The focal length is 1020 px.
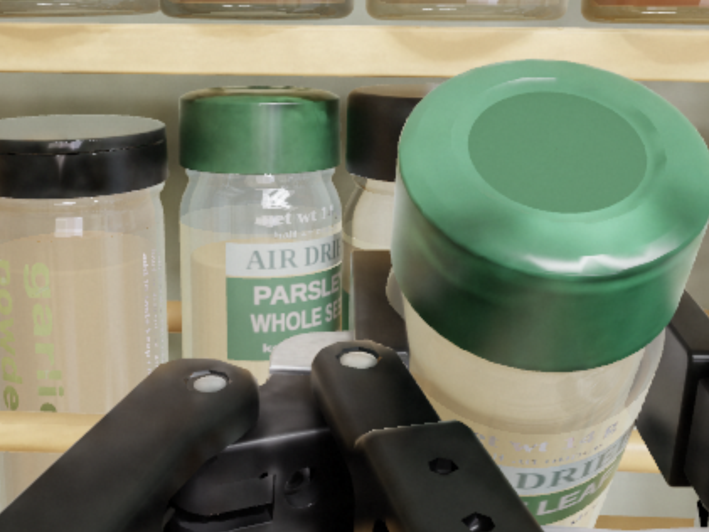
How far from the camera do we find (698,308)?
0.151m

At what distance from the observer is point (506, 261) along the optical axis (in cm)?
11.8

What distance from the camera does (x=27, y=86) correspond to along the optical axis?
0.971ft

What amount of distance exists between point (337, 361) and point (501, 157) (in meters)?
0.032

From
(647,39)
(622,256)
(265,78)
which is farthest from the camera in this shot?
(265,78)

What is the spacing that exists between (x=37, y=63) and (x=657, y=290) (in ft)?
0.526

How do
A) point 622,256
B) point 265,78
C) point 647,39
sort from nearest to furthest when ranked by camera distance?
point 622,256
point 647,39
point 265,78

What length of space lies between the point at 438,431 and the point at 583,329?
0.093 feet

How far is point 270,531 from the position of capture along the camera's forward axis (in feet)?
0.414

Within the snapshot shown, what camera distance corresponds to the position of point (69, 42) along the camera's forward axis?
0.229 meters

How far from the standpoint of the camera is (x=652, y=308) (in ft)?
0.415

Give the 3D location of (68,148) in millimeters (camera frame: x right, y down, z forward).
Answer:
(-63, -26, 222)

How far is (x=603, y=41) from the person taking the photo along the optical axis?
0.225 m

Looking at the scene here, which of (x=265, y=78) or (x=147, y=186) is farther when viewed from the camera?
(x=265, y=78)

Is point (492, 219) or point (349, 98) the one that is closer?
point (492, 219)

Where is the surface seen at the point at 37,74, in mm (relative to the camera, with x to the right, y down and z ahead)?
(-93, -56, 295)

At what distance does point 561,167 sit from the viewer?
12.7cm

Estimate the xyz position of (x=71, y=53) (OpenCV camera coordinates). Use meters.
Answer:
(-0.065, -0.049, 0.230)

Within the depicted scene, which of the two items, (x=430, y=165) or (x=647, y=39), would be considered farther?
(x=647, y=39)

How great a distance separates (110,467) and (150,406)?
1.2cm

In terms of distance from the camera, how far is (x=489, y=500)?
0.095m
